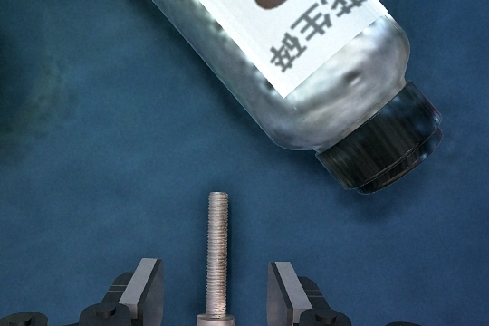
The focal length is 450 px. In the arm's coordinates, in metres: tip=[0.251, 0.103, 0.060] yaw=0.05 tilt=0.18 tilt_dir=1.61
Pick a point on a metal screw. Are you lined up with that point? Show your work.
Metal screw: at (215, 271)
Going straight down, the gripper lands at: (215, 279)
Gap right in the picture ≈ 0.000 m
Gap up in the picture ≈ 0.003 m
Picture right, in the arm's axes = (cos(yaw), sin(yaw)) = (cos(0.05), sin(0.05)) = (0.999, 0.050)
Picture up, in the arm's axes = (-sin(yaw), cos(yaw)) = (-0.050, 0.999)
Move = gap right × picture right + gap up × picture up = 0.000 × (0.999, 0.050) + 0.003 × (-0.050, 0.999) = (0.000, 0.003) m
Goal = tip + move = (0.251, 0.103) + (0.000, 0.003) = (0.251, 0.106) m
Distance to move = √(0.000² + 0.003²) = 0.003 m
Lined up (within 0.02 m)? 0.003 < 0.02, so yes
